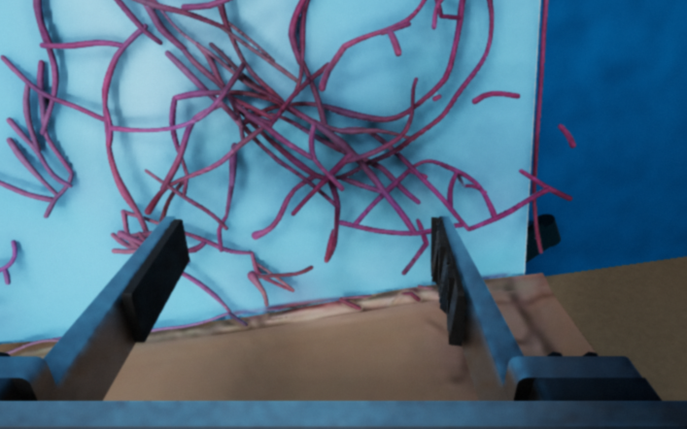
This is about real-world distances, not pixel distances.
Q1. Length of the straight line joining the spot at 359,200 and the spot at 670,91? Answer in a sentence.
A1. A straight line from the spot at 359,200 to the spot at 670,91 would be 1060mm long.

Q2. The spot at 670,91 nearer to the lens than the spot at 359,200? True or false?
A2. false

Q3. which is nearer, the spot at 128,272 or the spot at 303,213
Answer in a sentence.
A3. Measured from the camera, the closer of the spot at 128,272 and the spot at 303,213 is the spot at 128,272.

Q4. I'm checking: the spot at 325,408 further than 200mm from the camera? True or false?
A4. false

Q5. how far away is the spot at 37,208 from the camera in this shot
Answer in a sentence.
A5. The distance between the lens and the spot at 37,208 is 245mm.

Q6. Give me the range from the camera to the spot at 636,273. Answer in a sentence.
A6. The camera depth at the spot at 636,273 is 275mm.

